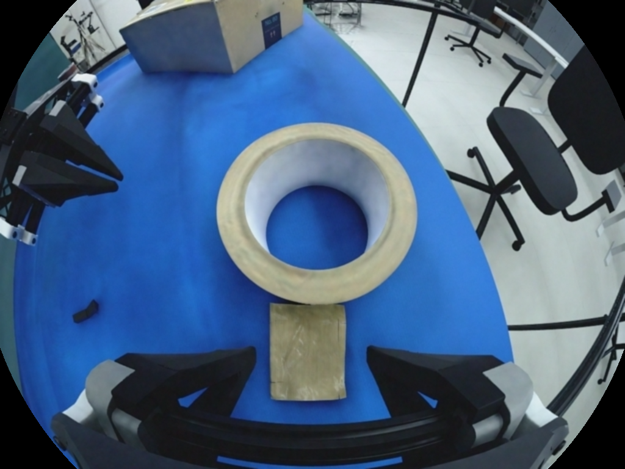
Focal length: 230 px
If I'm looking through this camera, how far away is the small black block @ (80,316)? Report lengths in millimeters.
134 millimeters
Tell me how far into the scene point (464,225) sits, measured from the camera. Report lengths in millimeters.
166 millimeters
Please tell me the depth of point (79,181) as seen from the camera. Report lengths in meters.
0.10 meters
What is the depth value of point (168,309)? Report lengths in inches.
6 inches
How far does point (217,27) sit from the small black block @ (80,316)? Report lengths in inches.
13 inches
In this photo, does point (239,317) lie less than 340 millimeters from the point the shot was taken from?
Yep
